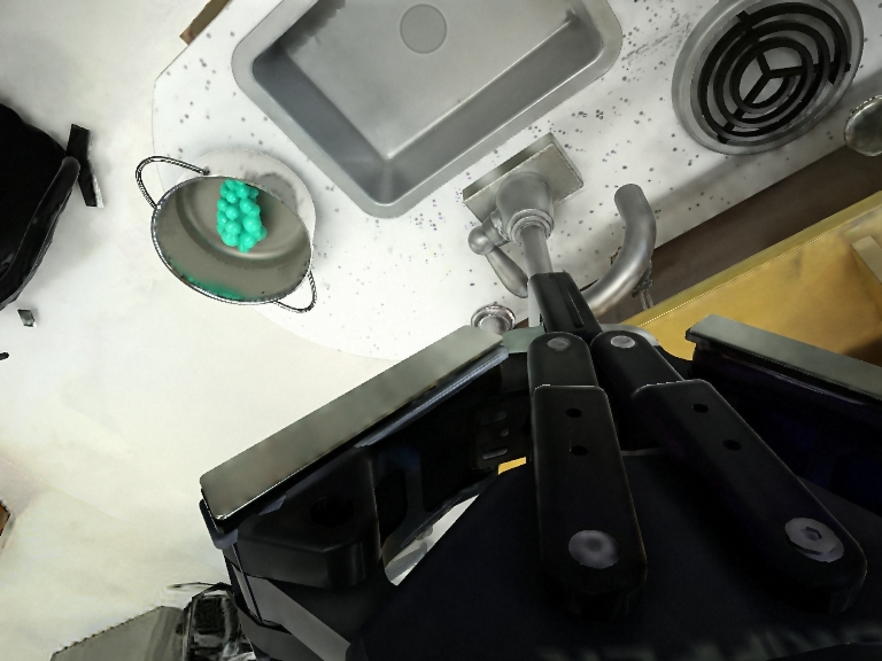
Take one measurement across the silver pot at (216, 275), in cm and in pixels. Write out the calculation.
Real size ≈ 12.9 cm
Opposite edges: (150, 232), (313, 230)
Size in pixels = √((313 − 150)² + (232 − 230)²) = 163 px
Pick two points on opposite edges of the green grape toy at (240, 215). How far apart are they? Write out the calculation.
Real size ≈ 3.4 cm
Opposite edges: (217, 214), (259, 216)
Size in pixels = √((259 − 217)² + (216 − 214)²) = 42 px
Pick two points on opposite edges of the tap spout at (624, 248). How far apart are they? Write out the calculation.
Real size ≈ 8.5 cm
Opposite edges: (602, 314), (644, 193)
Size in pixels = √((644 − 602)² + (314 − 193)²) = 128 px
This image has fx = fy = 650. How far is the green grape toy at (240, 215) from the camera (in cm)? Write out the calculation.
Distance = focal length × real size ÷ size in pixels = 650 × 3.4 ÷ 42 = 52.6 cm
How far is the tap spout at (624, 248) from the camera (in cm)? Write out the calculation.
Distance = focal length × real size ÷ size in pixels = 650 × 8.5 ÷ 128 = 43.2 cm
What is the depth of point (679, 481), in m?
0.094
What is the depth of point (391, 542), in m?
0.111
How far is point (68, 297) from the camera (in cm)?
138.8
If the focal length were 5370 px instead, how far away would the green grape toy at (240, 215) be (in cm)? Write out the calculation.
Distance = focal length × real size ÷ size in pixels = 5370 × 3.4 ÷ 42 = 434.7 cm
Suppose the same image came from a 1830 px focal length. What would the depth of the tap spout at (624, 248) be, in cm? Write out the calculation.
Distance = focal length × real size ÷ size in pixels = 1830 × 8.5 ÷ 128 = 121.5 cm
